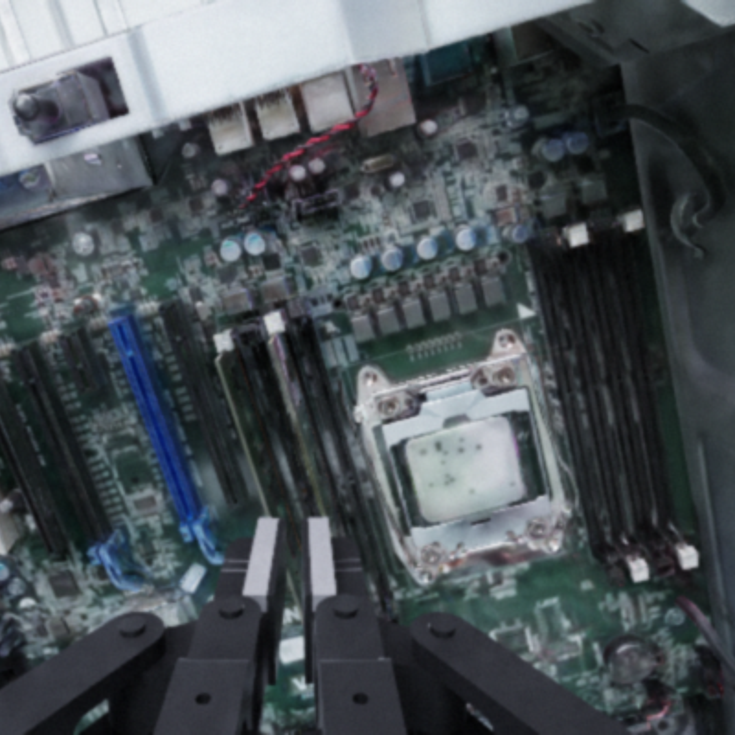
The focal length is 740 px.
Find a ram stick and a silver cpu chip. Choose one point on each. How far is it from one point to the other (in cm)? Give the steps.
Ram stick: at (313, 460), depth ≈ 28.2 cm
Silver cpu chip: at (493, 476), depth ≈ 30.1 cm
Gap in the image plane ≈ 7.4 cm
Depth gap = 30.1 - 28.2 = 1.9 cm
Straight-line distance = √(gap in the image plane² + depth gap²) = √(7.4² + 1.9²) = 7.6 cm
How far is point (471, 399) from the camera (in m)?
0.292
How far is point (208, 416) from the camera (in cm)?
29.1
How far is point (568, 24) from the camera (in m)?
0.213
